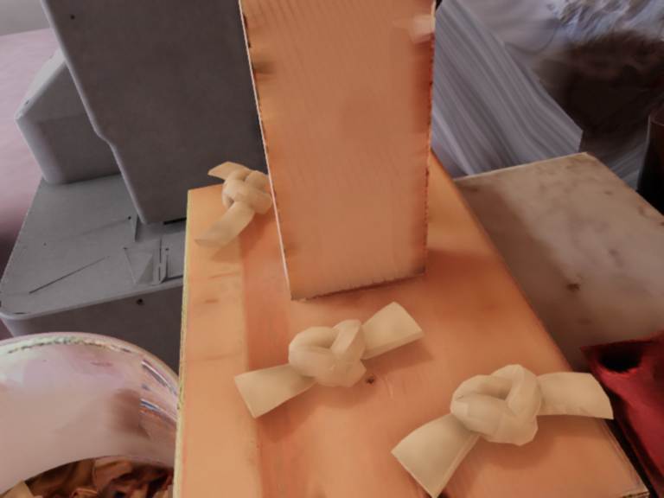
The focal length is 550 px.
What is the distance between the loose tan knot at (239,178) and the spot at pixel (551,477), measured point to point?
=> 7.5 inches.
What is the distance between the spot at pixel (143,9) and the spot at pixel (136,98), measured point to point?
=> 3.6 inches.
What is the distance between the spot at pixel (657,376) and the spot at pixel (449,210), measured point to point?
=> 4.4 inches.
What is the distance between the spot at pixel (88,136) and the spot at pixel (411,67), measured point to point?
=> 27.3 inches.
Identify whichever of the loose tan knot at (239,178) and the spot at pixel (551,477) lies farther from the camera.
=> The loose tan knot at (239,178).
I'd like to know how much farther the spot at pixel (657,376) is than the spot at pixel (411,67) from where the camera is.
=> 1.3 inches.
